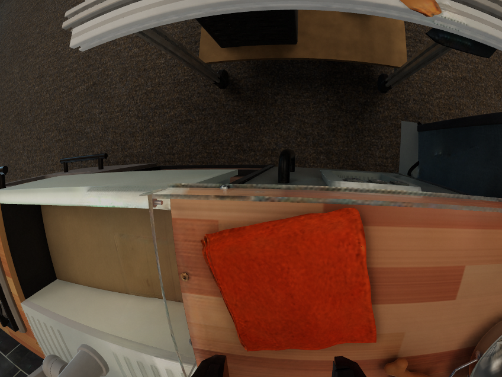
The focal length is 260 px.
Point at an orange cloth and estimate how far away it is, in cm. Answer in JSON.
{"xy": [283, 281], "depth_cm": 16.8}
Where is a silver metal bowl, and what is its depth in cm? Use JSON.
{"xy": [492, 364], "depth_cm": 18.7}
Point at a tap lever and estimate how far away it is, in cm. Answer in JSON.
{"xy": [44, 368], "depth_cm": 17.3}
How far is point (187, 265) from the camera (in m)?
0.18
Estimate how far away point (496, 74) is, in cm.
55.8
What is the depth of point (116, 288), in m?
0.31
